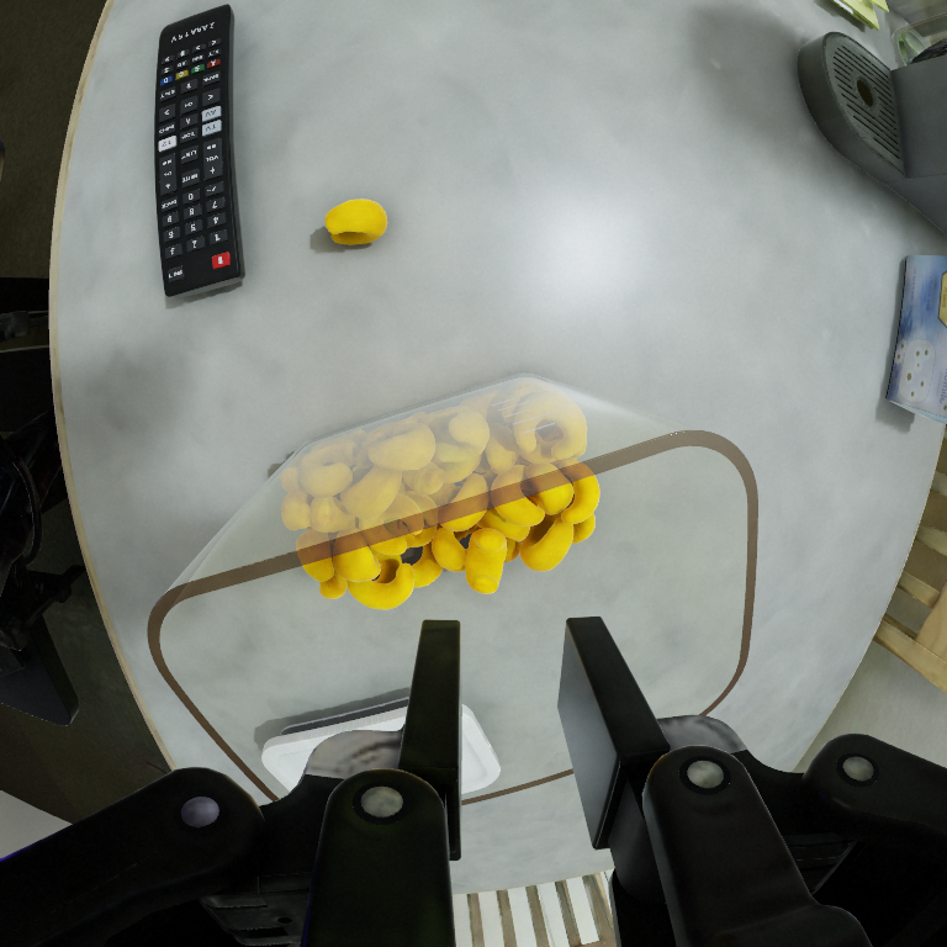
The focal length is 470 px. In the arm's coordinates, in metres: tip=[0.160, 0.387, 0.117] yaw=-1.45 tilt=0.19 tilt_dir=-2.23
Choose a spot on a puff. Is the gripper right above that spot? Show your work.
Puff: at (477, 559)
Spot straight below the gripper: (448, 451)
Gap right in the image ≈ 0.012 m
Gap up in the image ≈ -0.051 m
Image right, in the arm's axes = (cos(yaw), sin(yaw)) = (cos(-1.45), sin(-1.45)) = (0.121, -0.993)
Image up, in the arm's axes = (-sin(yaw), cos(yaw)) = (0.993, 0.121)
Move = gap right × image right + gap up × image up = 0.012 × (0.121, -0.993) + (-0.051) × (0.993, 0.121) = (-0.049, -0.018) m
Goal = tip + move = (0.160, 0.387) + (-0.049, -0.018) = (0.111, 0.369) m
Distance to move = √((-0.049)² + (-0.018)²) = 0.052 m
Lined up (within 0.02 m)? 0.052 ≥ 0.02, so no
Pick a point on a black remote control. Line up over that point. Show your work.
Black remote control: at (197, 123)
Spot straight below the gripper: (448, 451)
Gap right in the image ≈ -0.120 m
Gap up in the image ≈ 0.171 m
Image right, in the arm's axes = (cos(yaw), sin(yaw)) = (cos(-1.45), sin(-1.45)) = (0.121, -0.993)
Image up, in the arm's axes = (-sin(yaw), cos(yaw)) = (0.993, 0.121)
Move = gap right × image right + gap up × image up = -0.120 × (0.121, -0.993) + 0.171 × (0.993, 0.121) = (0.155, 0.140) m
Goal = tip + move = (0.160, 0.387) + (0.155, 0.140) = (0.315, 0.527) m
Distance to move = √(0.155² + 0.140²) = 0.209 m
Lined up already (within 0.02 m)? 0.209 ≥ 0.02, so no
